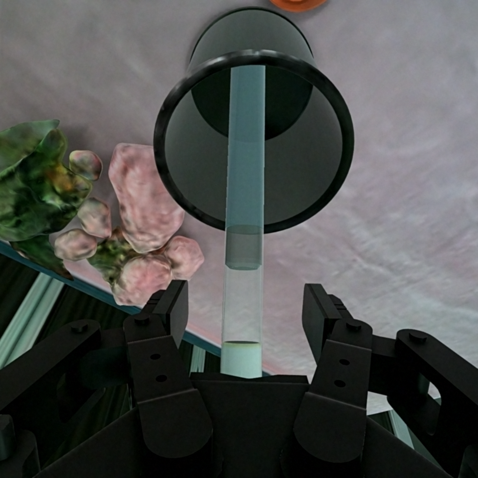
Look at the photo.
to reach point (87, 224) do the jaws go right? no
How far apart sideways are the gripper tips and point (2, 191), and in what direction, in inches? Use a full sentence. With respect to the gripper tips, the lateral displacement of point (2, 191) is 6.5 in to the left.
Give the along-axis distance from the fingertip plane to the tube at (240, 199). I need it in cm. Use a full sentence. The gripper's remaining advance to be level with the tube at (240, 199) is 2.1 cm.
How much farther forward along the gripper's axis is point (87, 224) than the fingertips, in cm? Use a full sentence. To be level with point (87, 224), the gripper must still advance 8.5 cm.
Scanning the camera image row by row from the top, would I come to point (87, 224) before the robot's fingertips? Yes.
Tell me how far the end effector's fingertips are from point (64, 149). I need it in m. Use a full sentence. The Euclidean distance from the gripper fingertips to point (64, 149) is 0.160 m.
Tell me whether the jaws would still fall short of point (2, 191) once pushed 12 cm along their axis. no
